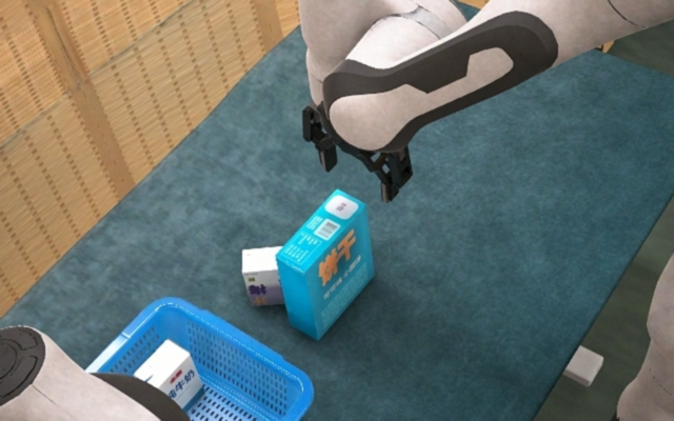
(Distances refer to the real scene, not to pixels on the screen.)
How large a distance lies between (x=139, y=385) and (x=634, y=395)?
0.699 metres

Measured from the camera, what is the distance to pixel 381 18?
945 mm

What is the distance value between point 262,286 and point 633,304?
1.139 meters

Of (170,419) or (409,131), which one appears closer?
(170,419)

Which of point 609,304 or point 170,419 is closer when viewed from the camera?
point 170,419

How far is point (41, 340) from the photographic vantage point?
0.651 m

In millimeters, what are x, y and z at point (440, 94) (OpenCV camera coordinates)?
(90, -101, 837)

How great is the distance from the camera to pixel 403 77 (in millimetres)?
844

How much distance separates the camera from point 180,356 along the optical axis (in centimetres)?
121.5

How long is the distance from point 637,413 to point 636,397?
18 mm

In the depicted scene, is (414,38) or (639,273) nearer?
(414,38)

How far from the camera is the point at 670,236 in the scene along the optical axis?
2289mm

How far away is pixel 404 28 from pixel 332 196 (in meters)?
0.417

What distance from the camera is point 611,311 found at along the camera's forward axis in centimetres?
217.1

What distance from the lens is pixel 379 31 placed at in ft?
3.024

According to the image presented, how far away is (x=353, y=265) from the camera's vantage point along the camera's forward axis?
1.328 m

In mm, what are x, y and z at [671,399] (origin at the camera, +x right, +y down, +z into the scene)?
(373, 211, 1073)

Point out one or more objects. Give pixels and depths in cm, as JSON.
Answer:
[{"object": "teal cookie box", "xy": [322, 249], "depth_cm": 123.8}, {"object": "blue basket", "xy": [174, 323], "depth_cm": 129.2}]
